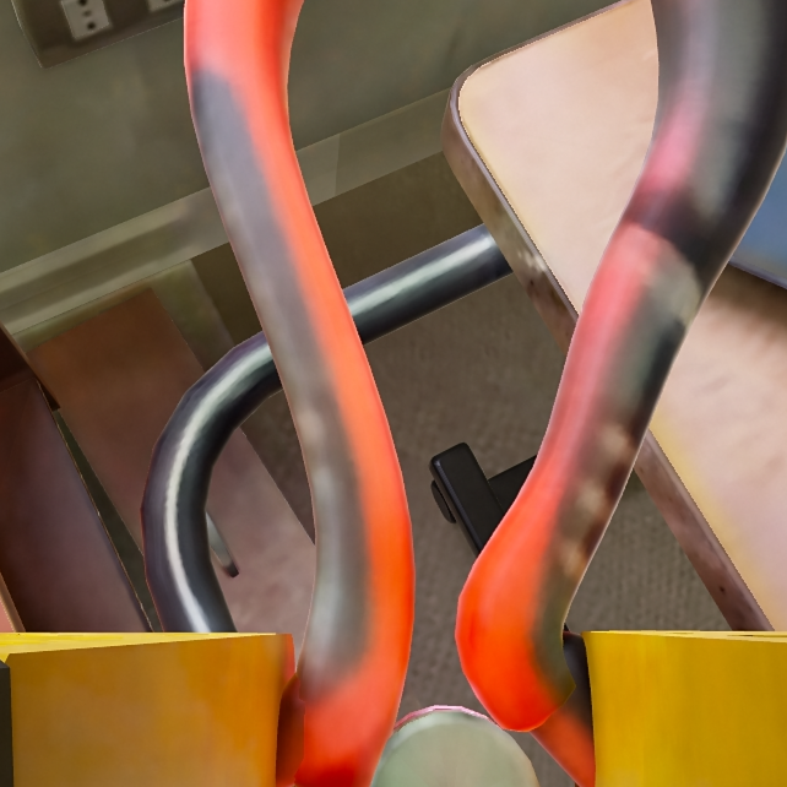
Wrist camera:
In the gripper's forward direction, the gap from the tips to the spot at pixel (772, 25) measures 1.4 cm.
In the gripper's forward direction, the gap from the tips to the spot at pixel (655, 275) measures 0.6 cm.
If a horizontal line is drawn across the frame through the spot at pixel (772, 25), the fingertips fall below it.
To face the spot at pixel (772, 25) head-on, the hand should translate 3.1 cm to the right and 5.6 cm up.
